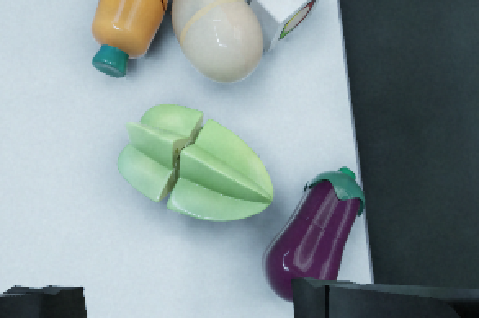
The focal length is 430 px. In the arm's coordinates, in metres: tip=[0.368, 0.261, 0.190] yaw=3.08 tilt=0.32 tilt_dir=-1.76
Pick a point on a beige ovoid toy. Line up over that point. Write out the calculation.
Beige ovoid toy: at (234, 26)
Going straight down, the gripper lands at: (185, 271)
Error right in the image ≈ 0.024 m
Error up in the image ≈ 0.120 m
Image right, in the arm's axes = (cos(yaw), sin(yaw)) = (cos(3.08), sin(3.08)) = (-0.998, 0.062)
Image up, in the arm's axes = (-sin(yaw), cos(yaw)) = (-0.062, -0.998)
Move = error right × image right + error up × image up = 0.024 × (-0.998, 0.062) + 0.120 × (-0.062, -0.998) = (-0.031, -0.118) m
Goal = tip + move = (0.368, 0.261) + (-0.031, -0.118) = (0.337, 0.143) m
Length of the move = √((-0.031)² + (-0.118)²) = 0.122 m
Lined up before the move (within 0.02 m)? 0.122 ≥ 0.02, so no
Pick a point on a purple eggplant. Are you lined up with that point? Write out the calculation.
Purple eggplant: at (306, 253)
Going straight down, the gripper lands at: (185, 271)
Error right in the image ≈ 0.057 m
Error up in the image ≈ 0.011 m
Image right, in the arm's axes = (cos(yaw), sin(yaw)) = (cos(3.08), sin(3.08)) = (-0.998, 0.062)
Image up, in the arm's axes = (-sin(yaw), cos(yaw)) = (-0.062, -0.998)
Move = error right × image right + error up × image up = 0.057 × (-0.998, 0.062) + 0.011 × (-0.062, -0.998) = (-0.058, -0.007) m
Goal = tip + move = (0.368, 0.261) + (-0.058, -0.007) = (0.310, 0.254) m
Length of the move = √((-0.058)² + (-0.007)²) = 0.058 m
Lined up (within 0.02 m)? 0.058 ≥ 0.02, so no
